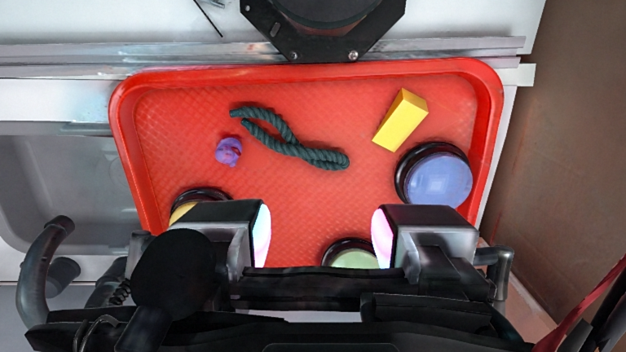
- If I'm looking through this camera, how far away is the blue button at pixel x=433, y=170? Give it in cm.
- 33.5 centimetres
- Which is farther out, the yellow wedge block at pixel x=394, y=120 or the surface at x=429, y=328?
- The yellow wedge block at pixel x=394, y=120
- Measure the straight-line distance from the blue button at pixel x=433, y=170 to the surface at x=63, y=328. Give it in cm.
- 32.5 centimetres
- How far is the yellow wedge block at pixel x=394, y=120 from the dark green rope at pixel x=343, y=163? Give it in cm.
- 7.2 centimetres
- how far away is the dark green rope at pixel x=343, y=163 from the camera in this shot
Give it in cm.
- 35.5 centimetres
- checking depth order, the surface at x=163, y=162 or the surface at x=299, y=59 nearer the camera?
- The surface at x=299, y=59
- Which is closest to the camera between the purple rubber duck at pixel x=231, y=147 and the surface at x=58, y=197?
- The purple rubber duck at pixel x=231, y=147
- Let me know the depth of the surface at x=337, y=119. Give it in cm.
- 34.9 centimetres
